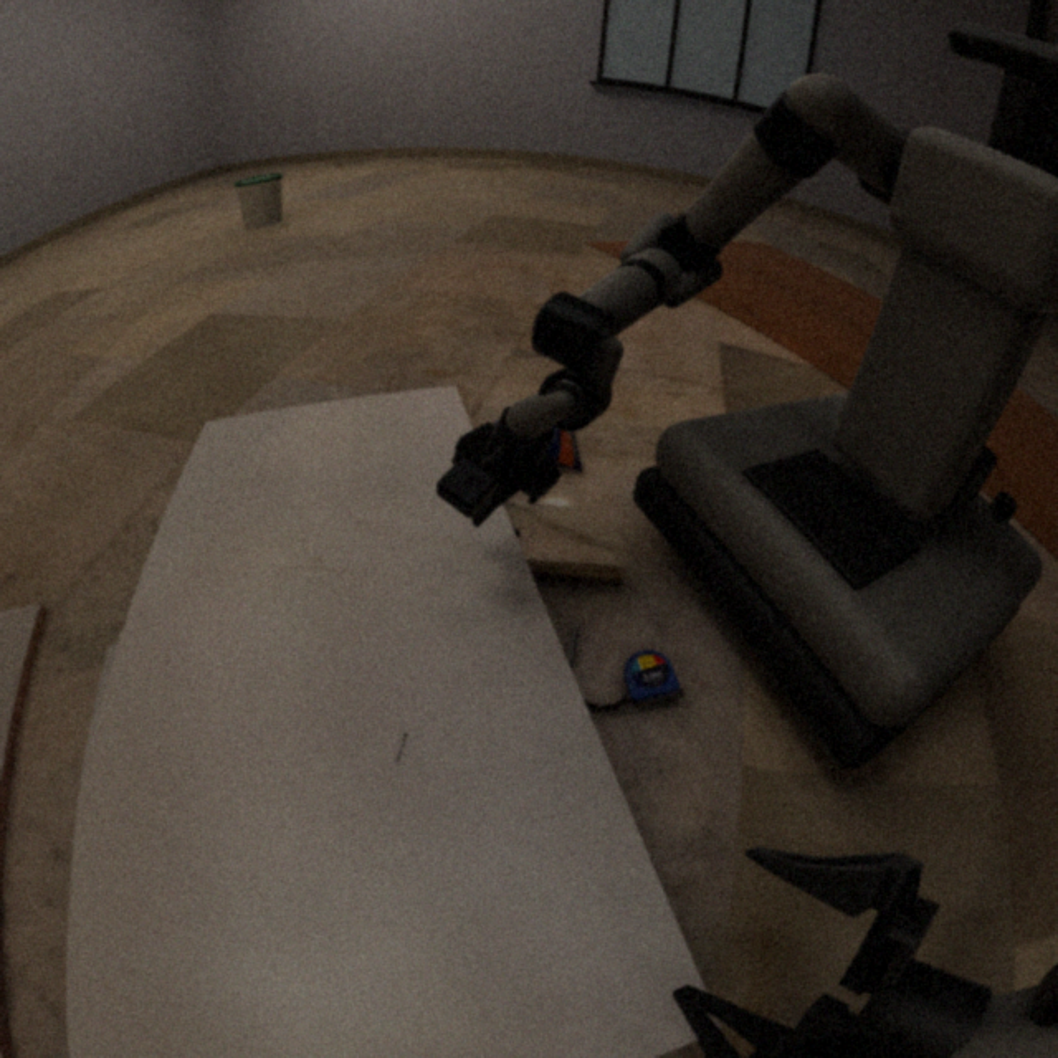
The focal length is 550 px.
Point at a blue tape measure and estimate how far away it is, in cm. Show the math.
Location: (653, 686)
Endpoints: (626, 662), (636, 707)
Apparent span = sqrt((636 - 626)^2 + (707 - 662)^2) = 46 px
Real span: about 5.3 cm
Depth = focal length * real span / apparent span = 550 * 5.3 / 46 = 63.4 cm
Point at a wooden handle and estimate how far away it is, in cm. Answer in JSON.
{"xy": [566, 574], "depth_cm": 71.9}
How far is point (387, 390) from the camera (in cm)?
107.0
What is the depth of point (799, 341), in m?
1.45
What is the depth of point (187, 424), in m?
0.97
